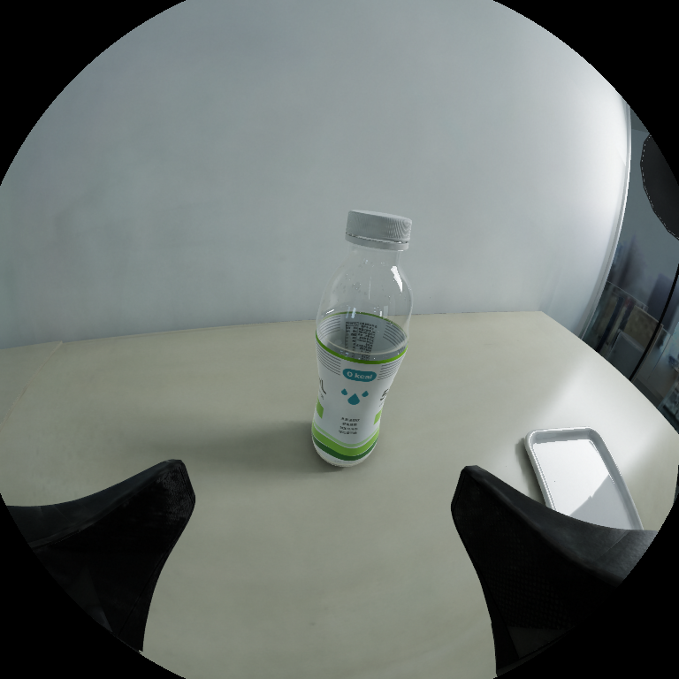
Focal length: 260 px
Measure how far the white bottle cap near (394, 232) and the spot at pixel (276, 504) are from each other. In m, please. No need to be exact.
Approx. 0.24 m.

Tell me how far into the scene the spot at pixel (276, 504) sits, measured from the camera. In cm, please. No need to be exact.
Approx. 20 cm.

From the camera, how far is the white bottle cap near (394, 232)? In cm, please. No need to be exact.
Approx. 13 cm.

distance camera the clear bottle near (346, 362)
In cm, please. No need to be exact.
Approx. 16 cm.

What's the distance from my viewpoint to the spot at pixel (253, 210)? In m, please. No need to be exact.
Approx. 0.35 m.

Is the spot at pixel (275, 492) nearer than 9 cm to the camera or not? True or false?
False.

